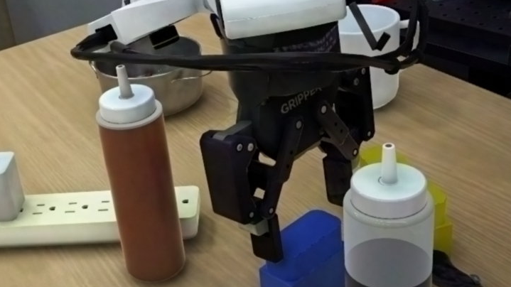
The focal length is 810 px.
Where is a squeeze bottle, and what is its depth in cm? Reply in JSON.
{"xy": [151, 178], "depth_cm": 58.4}
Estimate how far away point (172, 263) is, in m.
0.626
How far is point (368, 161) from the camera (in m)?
0.633
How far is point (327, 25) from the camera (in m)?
0.478
